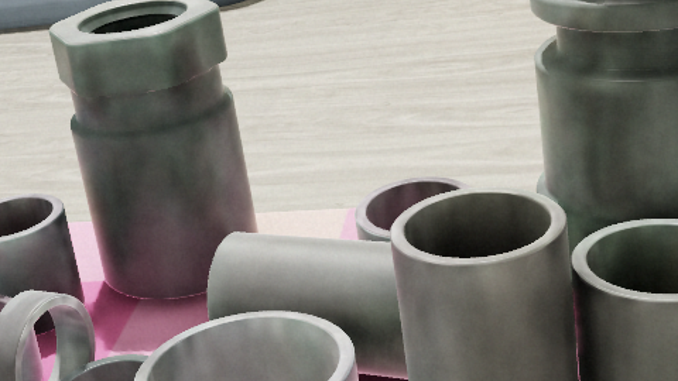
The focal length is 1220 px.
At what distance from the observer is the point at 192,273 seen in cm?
23.6

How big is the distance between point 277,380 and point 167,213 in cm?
4.6

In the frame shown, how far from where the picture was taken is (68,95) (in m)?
1.41

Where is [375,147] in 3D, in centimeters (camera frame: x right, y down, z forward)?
(3.2, -3.9, 111.9)

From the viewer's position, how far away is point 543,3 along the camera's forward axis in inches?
7.36

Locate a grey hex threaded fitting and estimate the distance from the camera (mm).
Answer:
[173, 226], 232 mm

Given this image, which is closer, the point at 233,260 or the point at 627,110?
the point at 627,110

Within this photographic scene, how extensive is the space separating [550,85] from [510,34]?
3.948 feet

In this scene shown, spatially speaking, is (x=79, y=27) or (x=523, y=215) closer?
(x=523, y=215)

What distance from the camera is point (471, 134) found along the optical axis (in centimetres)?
111.5

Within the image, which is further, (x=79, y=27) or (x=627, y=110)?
(x=79, y=27)

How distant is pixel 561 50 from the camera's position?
194 mm

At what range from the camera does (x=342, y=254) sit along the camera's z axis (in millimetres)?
199

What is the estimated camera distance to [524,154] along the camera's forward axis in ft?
3.47

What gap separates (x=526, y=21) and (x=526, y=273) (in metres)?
1.29

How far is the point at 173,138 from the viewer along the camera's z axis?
22.7cm

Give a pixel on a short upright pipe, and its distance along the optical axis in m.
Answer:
[634, 354], 0.153 m

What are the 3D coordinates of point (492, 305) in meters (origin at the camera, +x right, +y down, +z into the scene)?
(0.018, 0.014, 0.149)
